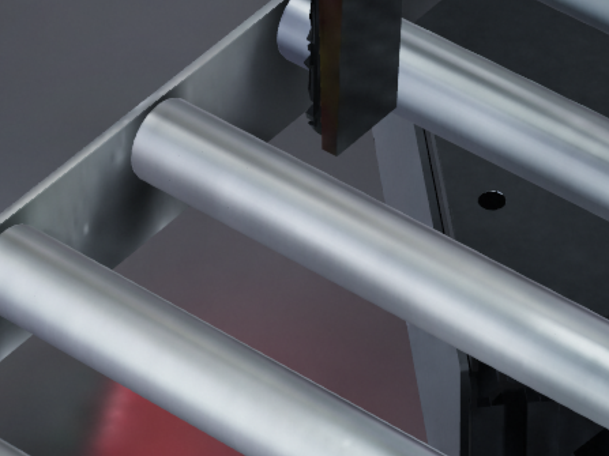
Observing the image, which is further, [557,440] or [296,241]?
[557,440]

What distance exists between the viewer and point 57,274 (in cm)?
106.4

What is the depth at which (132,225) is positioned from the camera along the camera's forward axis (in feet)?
3.738

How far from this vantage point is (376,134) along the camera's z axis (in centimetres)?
154.2

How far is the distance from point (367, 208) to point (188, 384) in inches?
3.11

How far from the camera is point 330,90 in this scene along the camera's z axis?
30.30 inches

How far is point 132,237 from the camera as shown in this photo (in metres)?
1.142

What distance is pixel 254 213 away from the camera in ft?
3.577

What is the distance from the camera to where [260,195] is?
3.572ft

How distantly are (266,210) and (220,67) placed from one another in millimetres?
70

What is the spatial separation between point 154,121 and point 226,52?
43 millimetres

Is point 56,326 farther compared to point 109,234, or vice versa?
point 109,234

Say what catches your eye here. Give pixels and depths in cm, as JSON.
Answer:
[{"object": "silver roller conveyor", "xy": [34, 274], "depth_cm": 106.6}]

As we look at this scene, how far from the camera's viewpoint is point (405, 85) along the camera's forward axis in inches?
44.31

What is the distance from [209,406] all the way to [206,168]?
3.59 inches

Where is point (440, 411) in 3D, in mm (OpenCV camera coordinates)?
(48, 65, 1371)

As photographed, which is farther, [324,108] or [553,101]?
[553,101]

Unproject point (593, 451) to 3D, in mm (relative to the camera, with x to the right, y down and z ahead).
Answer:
(108, 83, 1437)
